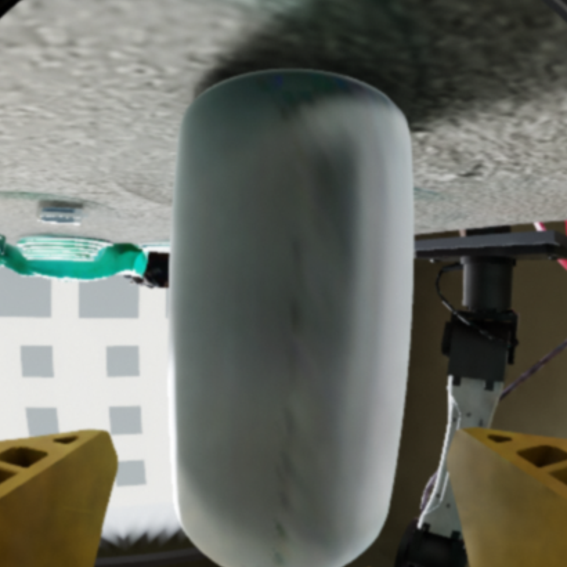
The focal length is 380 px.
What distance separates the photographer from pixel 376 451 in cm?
8.7

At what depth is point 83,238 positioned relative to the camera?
0.446m

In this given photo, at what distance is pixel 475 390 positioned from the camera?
36.4 centimetres

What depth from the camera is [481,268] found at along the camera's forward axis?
1.263 feet

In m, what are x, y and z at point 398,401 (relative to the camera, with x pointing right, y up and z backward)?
(0.031, -0.031, -0.094)

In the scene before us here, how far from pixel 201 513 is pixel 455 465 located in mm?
70

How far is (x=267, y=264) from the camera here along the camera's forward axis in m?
0.079

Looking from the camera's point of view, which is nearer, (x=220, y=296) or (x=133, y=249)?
(x=220, y=296)

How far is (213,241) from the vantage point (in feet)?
0.275

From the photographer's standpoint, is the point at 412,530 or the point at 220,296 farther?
the point at 412,530

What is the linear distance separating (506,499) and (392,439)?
3.7 cm

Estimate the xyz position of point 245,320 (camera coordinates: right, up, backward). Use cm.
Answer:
(-0.8, -0.8, -8.0)

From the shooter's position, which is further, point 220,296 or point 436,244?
point 436,244

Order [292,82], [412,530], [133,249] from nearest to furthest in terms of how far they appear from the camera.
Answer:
[292,82] → [412,530] → [133,249]

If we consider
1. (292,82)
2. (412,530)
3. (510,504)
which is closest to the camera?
(510,504)

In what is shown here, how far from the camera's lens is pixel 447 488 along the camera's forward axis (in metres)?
0.357

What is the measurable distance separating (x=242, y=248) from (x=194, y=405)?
0.040m

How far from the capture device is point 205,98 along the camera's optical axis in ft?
0.288

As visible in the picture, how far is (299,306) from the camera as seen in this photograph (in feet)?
0.259

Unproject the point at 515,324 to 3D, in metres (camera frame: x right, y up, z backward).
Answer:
(0.259, -0.044, -0.364)

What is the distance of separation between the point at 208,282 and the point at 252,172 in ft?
0.088

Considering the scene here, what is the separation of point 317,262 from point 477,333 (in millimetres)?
364
